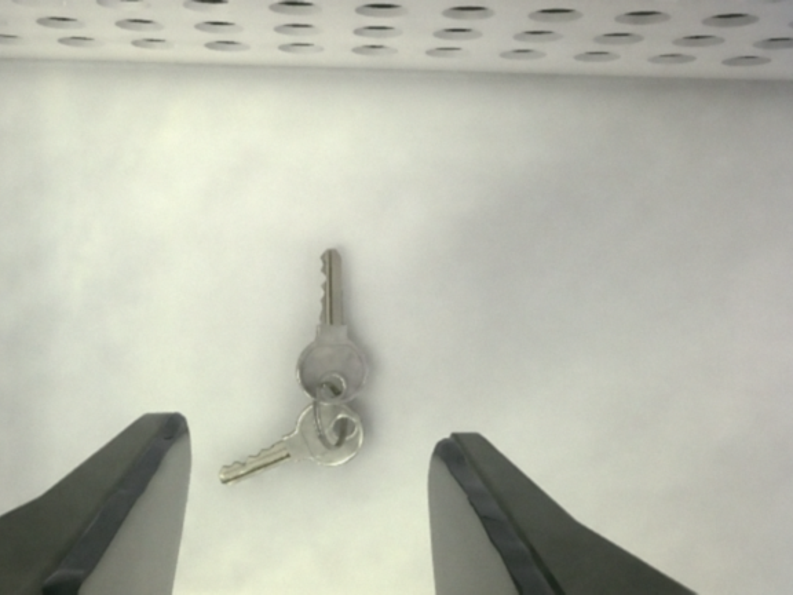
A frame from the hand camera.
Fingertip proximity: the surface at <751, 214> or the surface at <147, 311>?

Among the surface at <751, 214> and the surface at <147, 311>, the end effector's fingertips are closer to the surface at <147, 311>.

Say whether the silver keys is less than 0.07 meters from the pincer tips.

No

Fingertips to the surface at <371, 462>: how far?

The straight-line distance between the gripper tips and the surface at <371, 462> is 0.114 meters.

